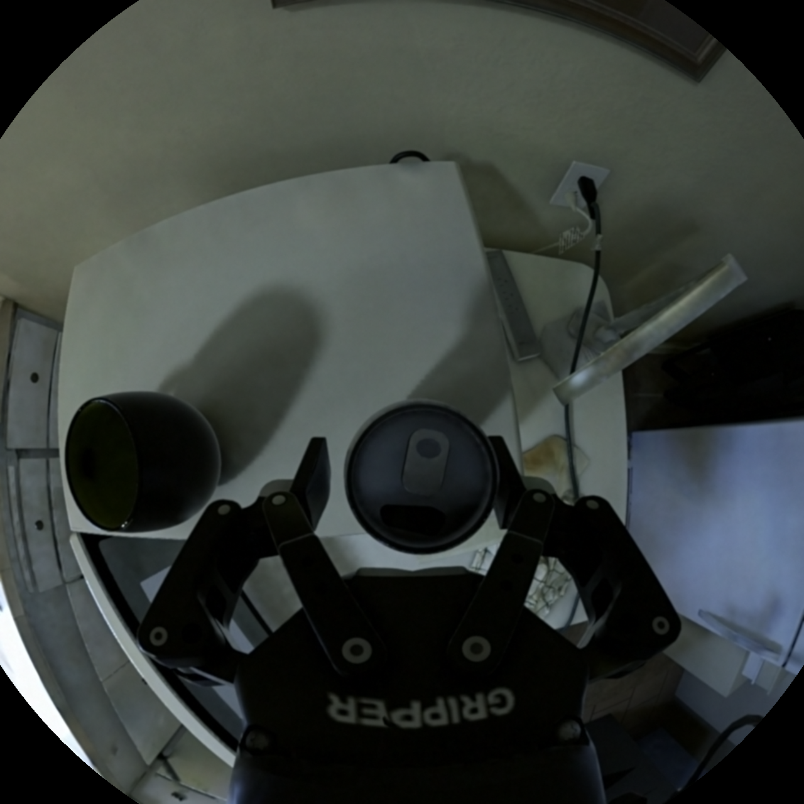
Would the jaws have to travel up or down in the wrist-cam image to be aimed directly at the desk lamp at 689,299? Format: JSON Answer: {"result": "up"}
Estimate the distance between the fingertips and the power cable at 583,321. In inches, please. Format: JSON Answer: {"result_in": 17.1}
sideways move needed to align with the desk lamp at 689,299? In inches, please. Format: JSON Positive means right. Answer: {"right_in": 13.0}
